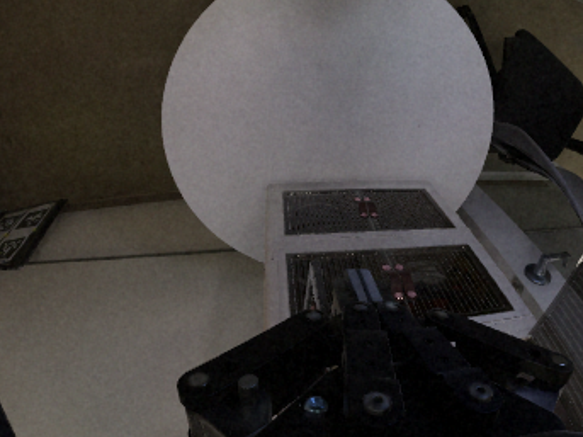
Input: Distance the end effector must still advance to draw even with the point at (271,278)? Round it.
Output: 41 centimeters
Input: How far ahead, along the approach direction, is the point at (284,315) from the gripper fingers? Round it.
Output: 32 centimeters
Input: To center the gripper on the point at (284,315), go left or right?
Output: left
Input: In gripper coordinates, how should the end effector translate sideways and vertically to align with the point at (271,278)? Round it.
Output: 6 centimeters left; 17 centimeters down
